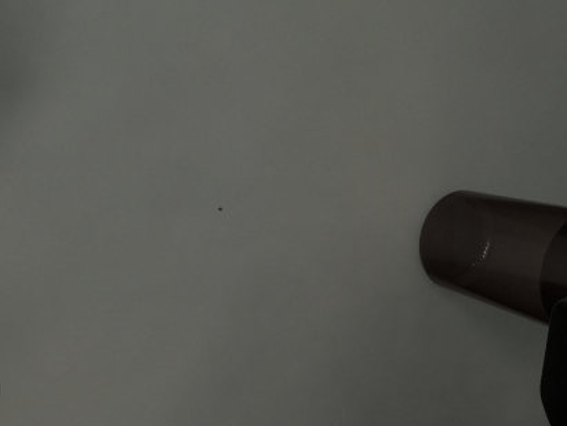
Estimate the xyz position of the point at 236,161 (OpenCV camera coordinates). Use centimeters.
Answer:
(-2.4, -2.6, 31.8)

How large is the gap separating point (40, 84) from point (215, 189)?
95 millimetres

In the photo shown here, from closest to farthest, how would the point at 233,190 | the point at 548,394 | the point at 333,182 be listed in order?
the point at 548,394 → the point at 233,190 → the point at 333,182

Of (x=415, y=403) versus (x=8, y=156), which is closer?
(x=8, y=156)

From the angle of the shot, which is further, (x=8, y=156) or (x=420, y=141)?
(x=420, y=141)

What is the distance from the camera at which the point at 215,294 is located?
32.4 cm

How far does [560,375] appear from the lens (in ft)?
0.347

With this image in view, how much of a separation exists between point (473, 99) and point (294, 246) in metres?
0.153

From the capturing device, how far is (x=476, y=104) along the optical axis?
396 millimetres

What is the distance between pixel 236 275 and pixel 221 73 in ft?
0.337

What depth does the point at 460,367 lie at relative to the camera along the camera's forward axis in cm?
42.6

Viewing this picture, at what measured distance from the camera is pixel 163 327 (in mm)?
313

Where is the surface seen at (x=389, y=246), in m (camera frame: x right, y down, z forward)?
(0.063, 0.020, 0.378)

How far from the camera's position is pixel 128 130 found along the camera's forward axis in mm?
288

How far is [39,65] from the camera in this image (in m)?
0.264

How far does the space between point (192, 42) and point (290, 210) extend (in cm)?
10.2

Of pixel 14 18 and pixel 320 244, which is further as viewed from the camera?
pixel 320 244

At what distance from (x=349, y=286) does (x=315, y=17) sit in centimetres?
15.2

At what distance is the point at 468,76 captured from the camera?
0.389 meters

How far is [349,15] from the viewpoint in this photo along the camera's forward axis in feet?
1.109

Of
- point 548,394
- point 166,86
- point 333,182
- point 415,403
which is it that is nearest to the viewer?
point 548,394

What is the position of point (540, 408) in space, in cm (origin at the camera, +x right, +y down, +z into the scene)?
(19.2, 14.6, 47.8)

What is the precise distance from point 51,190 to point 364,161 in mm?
170
